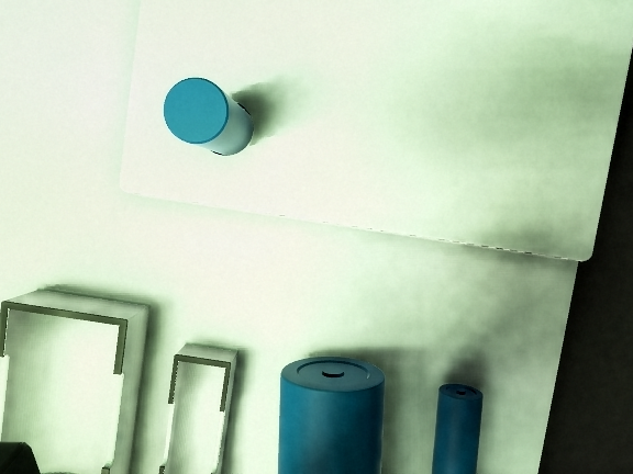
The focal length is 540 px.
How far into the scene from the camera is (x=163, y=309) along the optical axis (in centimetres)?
18.7

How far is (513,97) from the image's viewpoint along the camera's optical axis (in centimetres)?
16.4

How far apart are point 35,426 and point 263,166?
4.65 inches

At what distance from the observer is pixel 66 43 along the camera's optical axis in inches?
7.12

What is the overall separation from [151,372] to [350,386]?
0.243 feet

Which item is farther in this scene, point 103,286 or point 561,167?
point 103,286

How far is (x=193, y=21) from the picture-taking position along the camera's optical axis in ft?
0.54

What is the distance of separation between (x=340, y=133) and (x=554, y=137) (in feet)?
0.22

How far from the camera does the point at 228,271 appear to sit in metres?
0.18

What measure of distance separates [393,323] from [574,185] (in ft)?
0.24

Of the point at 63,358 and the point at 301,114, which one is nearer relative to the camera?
the point at 301,114

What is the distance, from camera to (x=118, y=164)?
0.18 m

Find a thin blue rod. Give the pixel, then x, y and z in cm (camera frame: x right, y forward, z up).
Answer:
[456, 401], at (4.5, 17.3, -5.3)

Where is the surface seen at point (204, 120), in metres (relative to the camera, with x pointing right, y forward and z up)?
(-0.027, 0.132, 0.028)

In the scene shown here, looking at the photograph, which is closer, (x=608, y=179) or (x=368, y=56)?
(x=368, y=56)

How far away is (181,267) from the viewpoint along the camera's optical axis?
0.19m

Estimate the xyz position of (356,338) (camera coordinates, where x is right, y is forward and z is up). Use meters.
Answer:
(0.014, 0.186, -0.035)

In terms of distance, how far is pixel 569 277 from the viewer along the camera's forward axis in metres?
0.18
